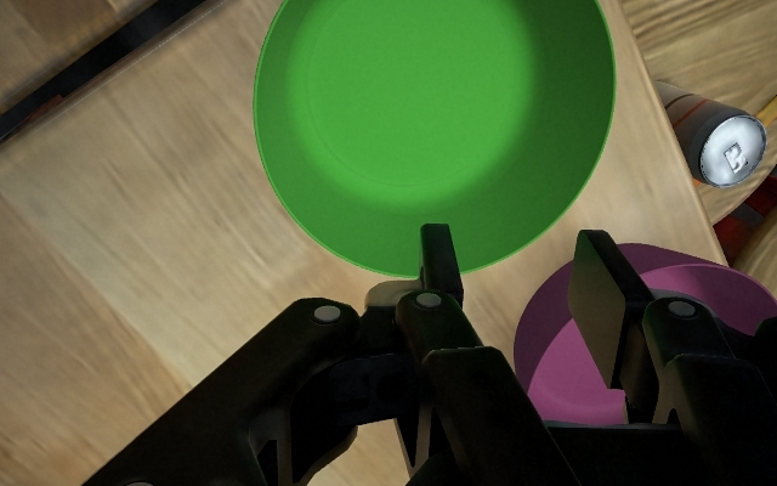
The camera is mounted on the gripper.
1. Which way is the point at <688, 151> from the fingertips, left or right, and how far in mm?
right by 198 mm
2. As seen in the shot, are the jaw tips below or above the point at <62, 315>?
above
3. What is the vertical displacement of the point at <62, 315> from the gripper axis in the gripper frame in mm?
down by 67 mm
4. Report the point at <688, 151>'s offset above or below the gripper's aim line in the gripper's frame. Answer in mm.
down by 78 mm
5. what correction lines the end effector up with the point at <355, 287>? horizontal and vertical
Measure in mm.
left by 45 mm / down by 66 mm
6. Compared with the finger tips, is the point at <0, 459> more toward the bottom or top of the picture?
bottom
